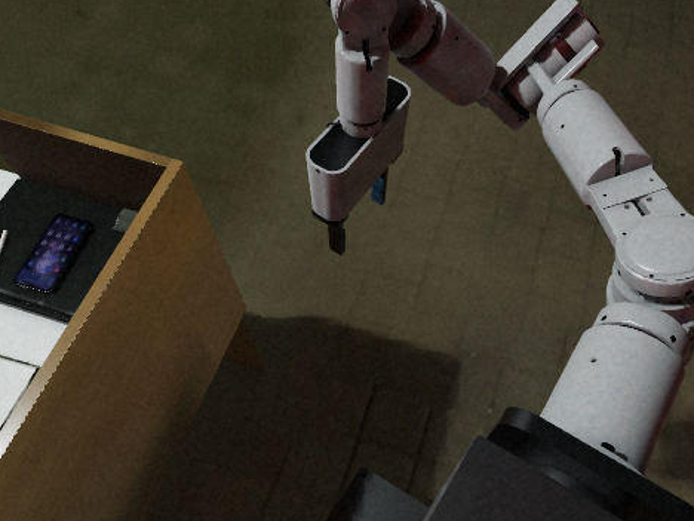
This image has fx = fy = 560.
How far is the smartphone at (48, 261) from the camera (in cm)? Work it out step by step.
True span ≈ 16.4 cm
Edges: (31, 289), (77, 218)
Apparent span = √((77 - 31)² + (289 - 218)²) = 85 px
Depth = focal length × true span / apparent span = 560 × 16.4 / 85 = 108.0 cm
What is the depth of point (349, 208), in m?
0.669
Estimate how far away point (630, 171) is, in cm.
54.2
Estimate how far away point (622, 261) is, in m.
0.486
